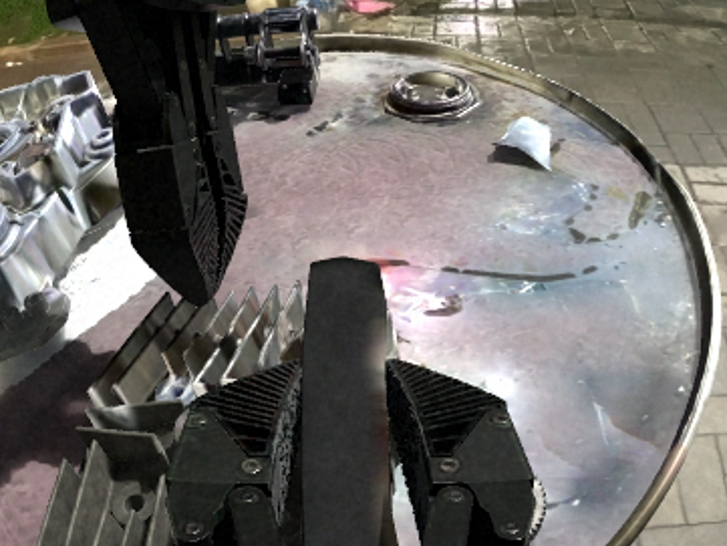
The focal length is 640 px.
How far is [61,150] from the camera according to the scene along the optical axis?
363 millimetres

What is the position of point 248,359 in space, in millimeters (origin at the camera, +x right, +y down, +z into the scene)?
(-50, 38, 274)

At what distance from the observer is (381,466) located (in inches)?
6.69

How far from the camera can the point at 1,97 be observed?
44.7cm

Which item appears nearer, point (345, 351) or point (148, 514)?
point (345, 351)

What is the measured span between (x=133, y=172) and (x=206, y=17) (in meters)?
0.09

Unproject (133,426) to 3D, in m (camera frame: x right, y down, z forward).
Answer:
(-0.097, 0.066, 0.257)

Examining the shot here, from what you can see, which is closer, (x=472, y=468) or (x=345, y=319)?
(x=472, y=468)

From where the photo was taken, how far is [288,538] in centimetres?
21.9

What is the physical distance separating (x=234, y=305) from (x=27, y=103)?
29.5 centimetres

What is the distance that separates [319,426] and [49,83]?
40.4cm

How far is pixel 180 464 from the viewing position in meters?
0.14

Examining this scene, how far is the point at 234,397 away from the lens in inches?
6.90

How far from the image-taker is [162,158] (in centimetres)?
23.0

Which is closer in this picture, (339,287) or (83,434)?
(339,287)

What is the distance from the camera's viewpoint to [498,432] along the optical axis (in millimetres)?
157

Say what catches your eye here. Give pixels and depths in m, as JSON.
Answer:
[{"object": "engine mount bracket", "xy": [280, 61], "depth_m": 0.531}]

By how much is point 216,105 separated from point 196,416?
15.5 centimetres
